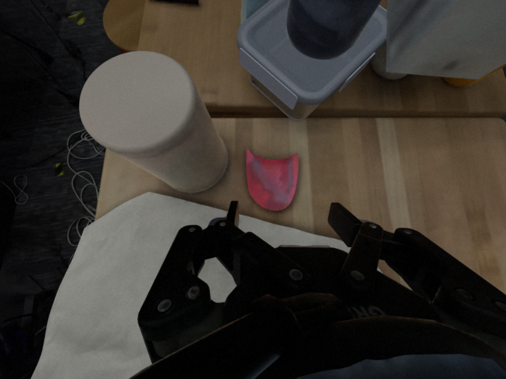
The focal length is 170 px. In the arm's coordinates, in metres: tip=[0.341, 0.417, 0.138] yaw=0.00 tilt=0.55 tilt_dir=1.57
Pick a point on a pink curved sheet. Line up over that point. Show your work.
Pink curved sheet: pixel (265, 178)
Spot straight below the gripper: (275, 207)
Offset right in the image ~ -0.011 m
Offset up in the image ~ 0.040 m
Image right, in the arm's axes = (cos(yaw), sin(yaw)) = (cos(0.00), sin(0.00)) = (1.000, 0.000)
Image up, in the arm's axes = (-sin(yaw), cos(yaw)) = (0.000, 1.000)
Move = offset right * image right + offset up * image up = -0.011 * (1.000, 0.000) + 0.040 * (0.000, 1.000) = (-0.011, 0.040) m
Target = tip + move = (0.341, 0.417) + (-0.011, 0.040) = (0.330, 0.457) m
Distance to move = sqrt((-0.011)**2 + 0.040**2) = 0.041 m
Lined up to begin with (within 0.02 m)? 0.041 >= 0.02, so no
